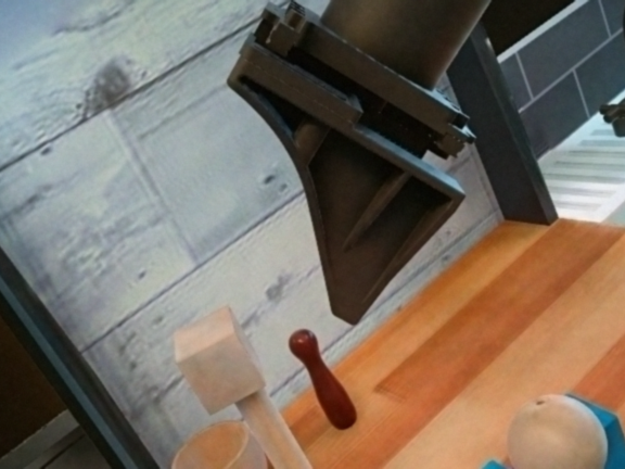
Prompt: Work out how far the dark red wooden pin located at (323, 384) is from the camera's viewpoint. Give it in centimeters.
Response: 46.1

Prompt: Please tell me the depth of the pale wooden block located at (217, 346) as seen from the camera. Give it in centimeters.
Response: 32.1

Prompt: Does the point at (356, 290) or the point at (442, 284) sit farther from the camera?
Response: point at (442, 284)

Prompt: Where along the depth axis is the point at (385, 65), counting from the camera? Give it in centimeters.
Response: 30.3

